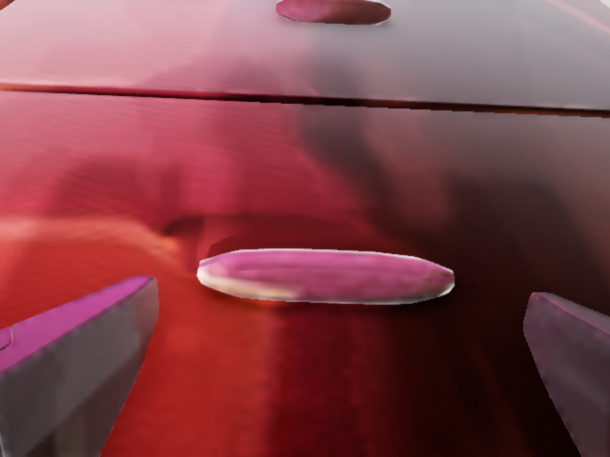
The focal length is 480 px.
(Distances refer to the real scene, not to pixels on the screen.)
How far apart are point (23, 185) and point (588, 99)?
0.280 metres

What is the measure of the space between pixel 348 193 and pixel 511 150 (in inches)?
3.36

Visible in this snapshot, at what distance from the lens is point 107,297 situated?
3.60 inches

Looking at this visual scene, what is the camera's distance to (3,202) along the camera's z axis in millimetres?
180

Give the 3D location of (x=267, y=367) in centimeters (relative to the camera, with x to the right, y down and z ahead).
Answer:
(-1.0, 3.8, 13.3)

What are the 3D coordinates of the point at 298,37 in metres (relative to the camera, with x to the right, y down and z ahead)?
(-0.004, -0.124, 0.311)

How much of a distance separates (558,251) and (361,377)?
0.299 ft

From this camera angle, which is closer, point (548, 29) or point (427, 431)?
point (427, 431)

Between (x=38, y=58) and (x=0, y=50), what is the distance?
2.6 centimetres

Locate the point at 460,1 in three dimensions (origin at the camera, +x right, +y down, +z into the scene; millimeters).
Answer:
(124, -181, 380)

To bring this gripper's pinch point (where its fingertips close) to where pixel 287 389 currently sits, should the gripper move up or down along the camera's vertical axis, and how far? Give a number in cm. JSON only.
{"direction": "down", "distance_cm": 2.5}

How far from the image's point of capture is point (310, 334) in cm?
14.1

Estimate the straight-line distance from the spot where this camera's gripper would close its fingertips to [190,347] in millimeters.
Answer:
51

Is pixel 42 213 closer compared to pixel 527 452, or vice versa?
pixel 527 452

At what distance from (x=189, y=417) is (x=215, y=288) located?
3.9 cm

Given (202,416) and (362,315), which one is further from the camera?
(362,315)

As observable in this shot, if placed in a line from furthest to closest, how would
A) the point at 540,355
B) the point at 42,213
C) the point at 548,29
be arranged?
the point at 548,29
the point at 42,213
the point at 540,355

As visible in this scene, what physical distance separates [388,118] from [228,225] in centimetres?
10.7

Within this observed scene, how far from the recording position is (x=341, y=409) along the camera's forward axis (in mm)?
124

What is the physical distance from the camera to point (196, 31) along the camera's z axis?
1.023ft

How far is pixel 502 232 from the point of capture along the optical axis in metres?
0.177

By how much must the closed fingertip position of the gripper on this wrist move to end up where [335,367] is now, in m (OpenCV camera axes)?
(0.000, 0.021, 0.022)

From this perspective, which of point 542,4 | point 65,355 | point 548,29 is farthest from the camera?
point 542,4

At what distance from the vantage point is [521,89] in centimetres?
26.7

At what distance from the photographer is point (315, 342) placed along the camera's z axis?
5.49 inches

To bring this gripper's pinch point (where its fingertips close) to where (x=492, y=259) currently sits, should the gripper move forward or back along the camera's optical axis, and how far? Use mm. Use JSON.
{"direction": "forward", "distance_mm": 55}

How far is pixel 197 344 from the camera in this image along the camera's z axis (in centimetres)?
13.8
